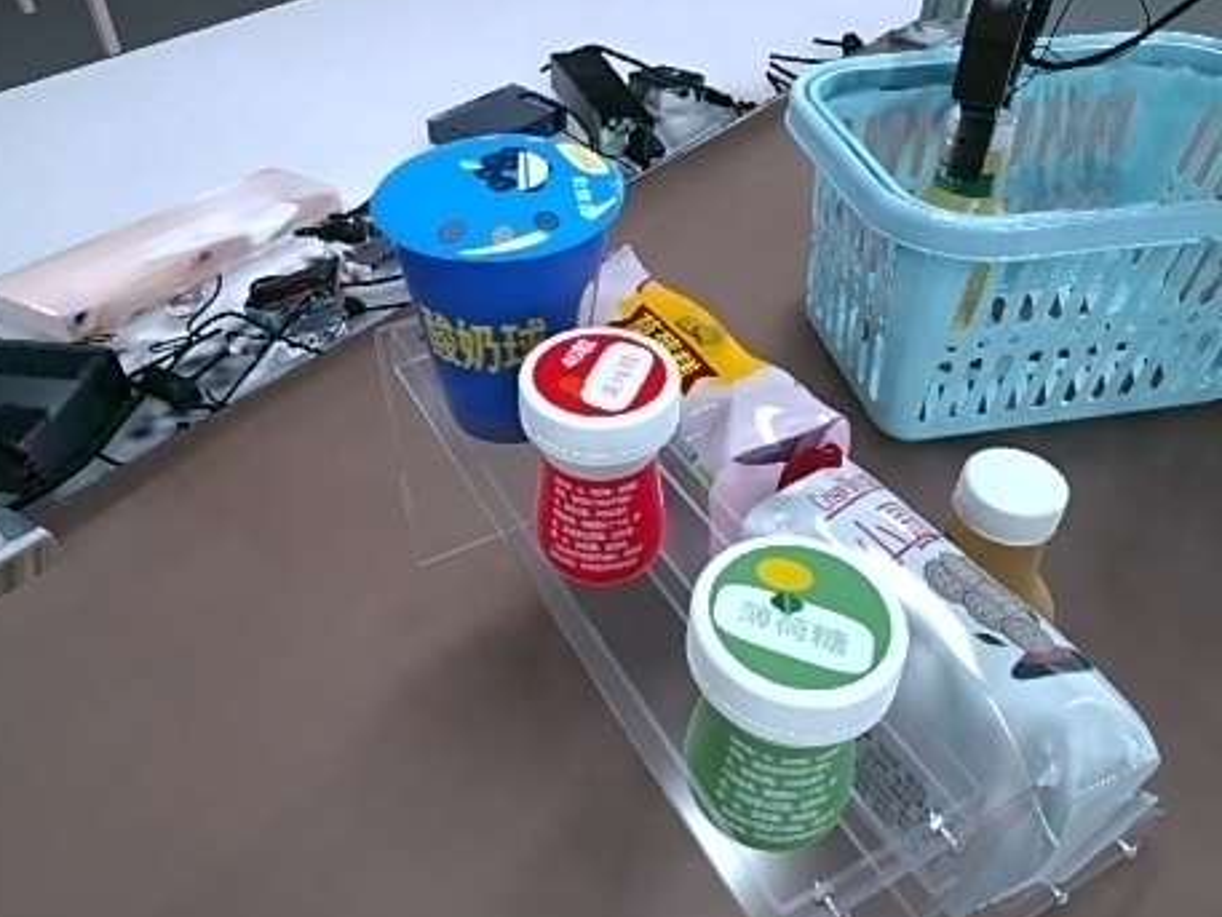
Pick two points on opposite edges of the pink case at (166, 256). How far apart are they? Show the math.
Real size ≈ 30.5 cm
Edge pixels: (10, 320), (336, 187)
Size in the image = √((336 - 10)² + (320 - 187)²) = 352 px
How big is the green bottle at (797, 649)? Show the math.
Real size ≈ 9.2 cm
Edge pixels: (793, 850), (800, 537)
Size in the image = √((800 - 793)² + (850 - 537)²) = 313 px
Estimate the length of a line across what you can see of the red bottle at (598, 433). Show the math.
Real size ≈ 9.5 cm
Edge pixels: (598, 329), (598, 585)
Size in the image = 585 - 329 = 256 px
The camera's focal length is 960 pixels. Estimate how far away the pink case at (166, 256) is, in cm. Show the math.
Distance from the camera = focal length × real size / size in the image = 960 × 30.5 / 352 = 83.2 cm
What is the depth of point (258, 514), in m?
0.615
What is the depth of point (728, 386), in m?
0.404
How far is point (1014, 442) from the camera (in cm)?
63.7
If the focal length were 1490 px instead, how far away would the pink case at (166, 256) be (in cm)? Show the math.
Distance from the camera = focal length × real size / size in the image = 1490 × 30.5 / 352 = 129.1 cm
